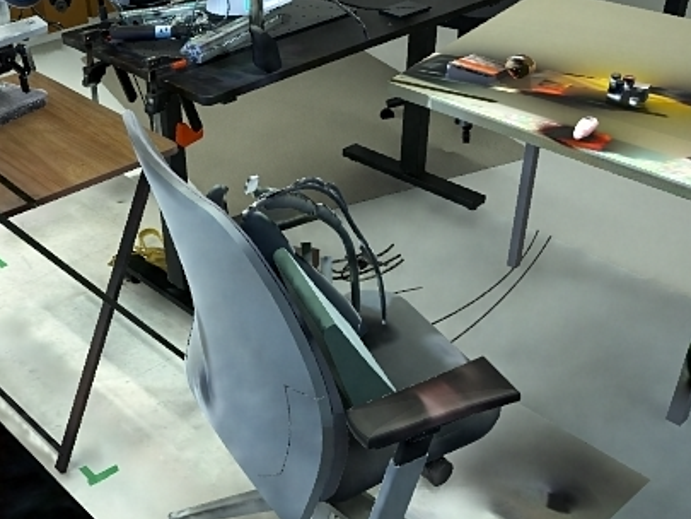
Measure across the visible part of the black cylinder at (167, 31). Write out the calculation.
Real size: about 25.0 cm
Opposite edges: (109, 34), (211, 29)
Apparent size = sqrt((211 - 109)^2 + (34 - 29)^2) = 102 px
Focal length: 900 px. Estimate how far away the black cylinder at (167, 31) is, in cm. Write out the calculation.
Distance = focal length * real size / apparent size = 900 * 25.0 / 102 = 220.6 cm
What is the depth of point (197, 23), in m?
2.19
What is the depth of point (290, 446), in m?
1.40
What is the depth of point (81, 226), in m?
3.06
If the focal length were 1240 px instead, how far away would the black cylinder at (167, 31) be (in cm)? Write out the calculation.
Distance = focal length * real size / apparent size = 1240 * 25.0 / 102 = 303.9 cm
